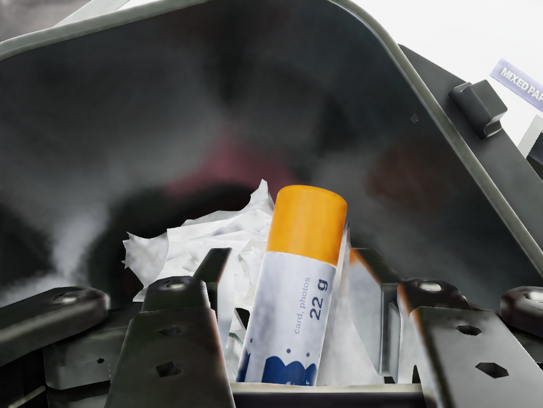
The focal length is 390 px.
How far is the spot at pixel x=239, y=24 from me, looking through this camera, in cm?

I'd estimate 12 cm.

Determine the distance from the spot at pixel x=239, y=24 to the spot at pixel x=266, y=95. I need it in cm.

My estimate is 4 cm.

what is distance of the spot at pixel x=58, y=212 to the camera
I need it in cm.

Close to 15 cm.

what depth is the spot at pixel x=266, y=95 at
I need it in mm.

Looks like 157 mm.

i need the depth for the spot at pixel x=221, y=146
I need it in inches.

It's about 7 in away.

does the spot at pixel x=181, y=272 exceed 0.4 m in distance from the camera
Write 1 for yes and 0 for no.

0

